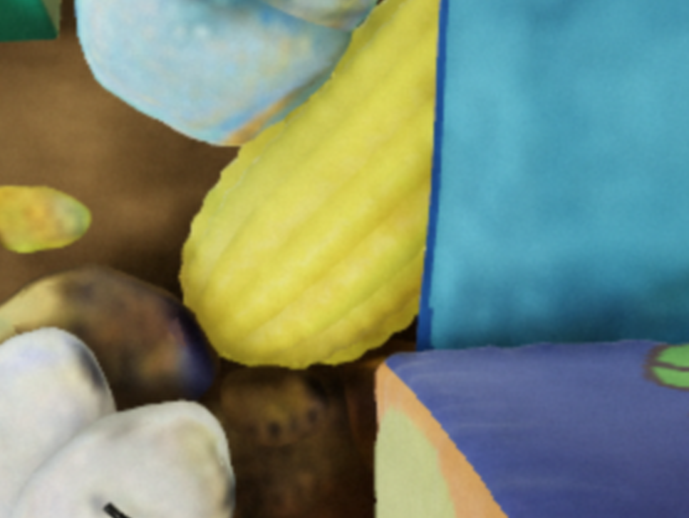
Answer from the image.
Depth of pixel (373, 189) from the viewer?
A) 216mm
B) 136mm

A

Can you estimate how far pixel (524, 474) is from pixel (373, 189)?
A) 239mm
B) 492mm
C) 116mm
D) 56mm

D

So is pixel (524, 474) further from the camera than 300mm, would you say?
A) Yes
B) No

B

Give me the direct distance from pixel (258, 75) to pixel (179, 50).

10mm

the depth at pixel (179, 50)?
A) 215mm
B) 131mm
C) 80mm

A

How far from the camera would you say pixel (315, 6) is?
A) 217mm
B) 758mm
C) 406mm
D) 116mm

A

